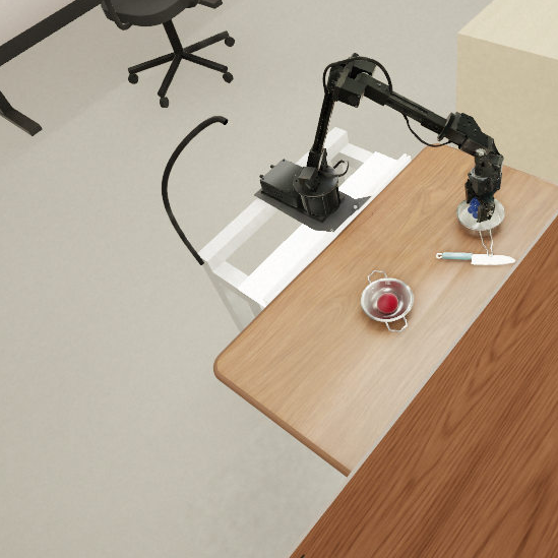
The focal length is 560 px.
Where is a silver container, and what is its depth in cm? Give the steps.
Location: (403, 290)
Opposite edges: (364, 289), (408, 312)
Size in the image = sqrt((408 - 364)^2 + (312 - 289)^2) = 50 px
Physical size ≈ 9.8 cm
Distance = focal length * physical size / size in the image = 560 * 9.8 / 50 = 109.8 cm
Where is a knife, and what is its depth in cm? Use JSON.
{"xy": [481, 259], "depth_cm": 110.2}
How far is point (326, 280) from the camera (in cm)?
114.6
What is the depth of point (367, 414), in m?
0.956
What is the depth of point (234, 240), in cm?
130.4
